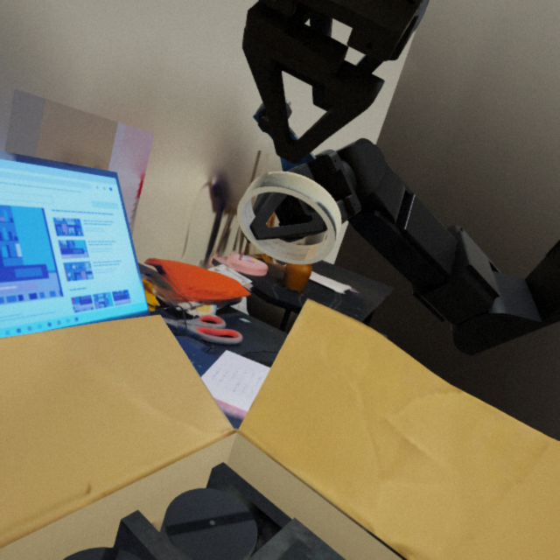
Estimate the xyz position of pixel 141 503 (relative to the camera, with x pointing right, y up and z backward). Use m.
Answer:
(-0.070, -0.112, -0.216)

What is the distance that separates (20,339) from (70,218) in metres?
0.36

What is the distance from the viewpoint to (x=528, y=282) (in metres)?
0.63

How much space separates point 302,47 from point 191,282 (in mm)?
639

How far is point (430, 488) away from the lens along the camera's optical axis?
0.708 feet

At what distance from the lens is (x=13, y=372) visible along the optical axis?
0.21 m

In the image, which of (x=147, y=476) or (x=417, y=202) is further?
(x=417, y=202)

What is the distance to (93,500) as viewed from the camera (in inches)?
7.42

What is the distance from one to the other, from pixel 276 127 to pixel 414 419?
0.581 ft

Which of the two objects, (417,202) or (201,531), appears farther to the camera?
(417,202)

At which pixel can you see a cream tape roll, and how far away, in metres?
(297, 187), 0.330 metres

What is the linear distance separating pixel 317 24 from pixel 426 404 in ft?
0.75

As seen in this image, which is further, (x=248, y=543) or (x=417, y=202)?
(x=417, y=202)

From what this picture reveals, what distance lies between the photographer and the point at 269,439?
26.0cm

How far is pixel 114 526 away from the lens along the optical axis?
206 mm

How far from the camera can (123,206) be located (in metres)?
0.63

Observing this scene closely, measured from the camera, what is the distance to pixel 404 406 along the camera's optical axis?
232mm

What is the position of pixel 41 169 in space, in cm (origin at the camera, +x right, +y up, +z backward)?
(-28.7, 13.3, -51.9)
